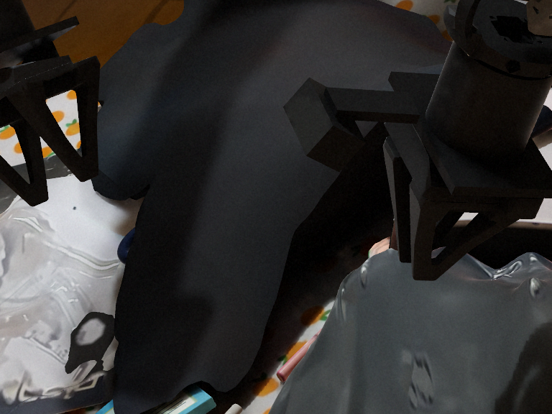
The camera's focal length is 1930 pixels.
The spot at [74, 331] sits 141.8 cm from the camera.
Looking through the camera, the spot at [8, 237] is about 149.2 cm away.
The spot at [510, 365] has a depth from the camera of 112.3 cm.
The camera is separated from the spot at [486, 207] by 104.4 cm.
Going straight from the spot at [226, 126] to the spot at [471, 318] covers 31.6 cm.
